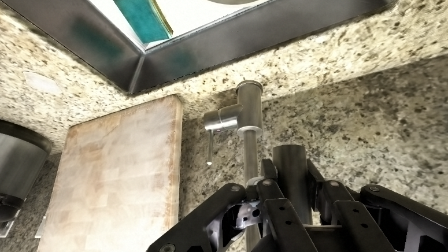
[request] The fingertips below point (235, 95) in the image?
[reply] yes
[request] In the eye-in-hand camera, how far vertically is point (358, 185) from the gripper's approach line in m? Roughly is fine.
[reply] down: 0.09
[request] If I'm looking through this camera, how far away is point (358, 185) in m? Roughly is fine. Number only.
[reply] 0.31
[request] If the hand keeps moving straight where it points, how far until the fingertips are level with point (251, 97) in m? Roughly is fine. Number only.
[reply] 0.24
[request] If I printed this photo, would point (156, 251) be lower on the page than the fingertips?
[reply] yes
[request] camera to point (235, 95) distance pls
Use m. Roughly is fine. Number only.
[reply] 0.45
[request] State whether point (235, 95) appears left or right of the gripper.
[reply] left
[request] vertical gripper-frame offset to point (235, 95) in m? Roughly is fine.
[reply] up: 0.03
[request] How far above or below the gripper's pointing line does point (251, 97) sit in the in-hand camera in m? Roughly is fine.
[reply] up: 0.03
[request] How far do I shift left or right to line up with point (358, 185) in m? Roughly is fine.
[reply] right: 0.14
